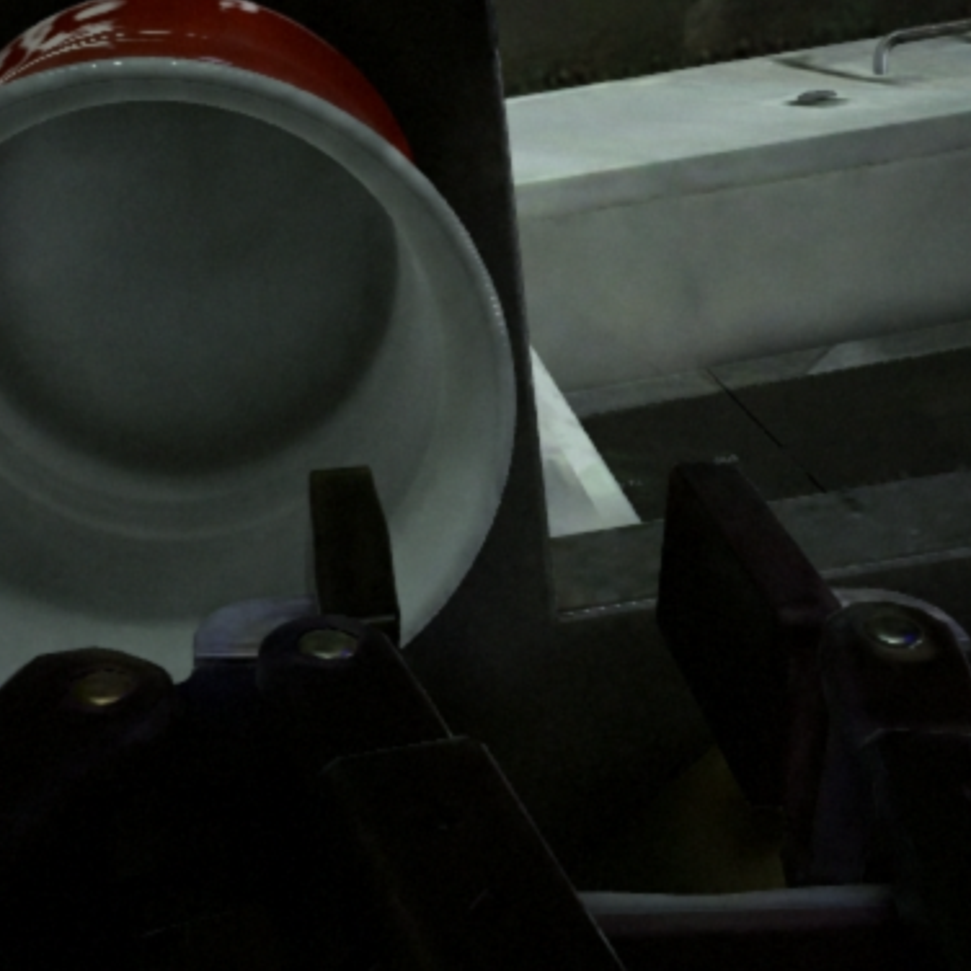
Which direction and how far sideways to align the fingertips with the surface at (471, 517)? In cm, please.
left 0.1
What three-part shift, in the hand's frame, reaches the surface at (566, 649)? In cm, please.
right 3.5; down 8.4; forward 11.6
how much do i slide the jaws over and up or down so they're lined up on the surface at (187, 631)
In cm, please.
left 4.0; down 3.4
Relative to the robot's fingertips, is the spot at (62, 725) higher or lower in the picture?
Lower.
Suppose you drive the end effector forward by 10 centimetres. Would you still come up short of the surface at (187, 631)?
No.
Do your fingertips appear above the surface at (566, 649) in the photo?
Yes.
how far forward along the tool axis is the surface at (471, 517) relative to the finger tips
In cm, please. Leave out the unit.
2.5
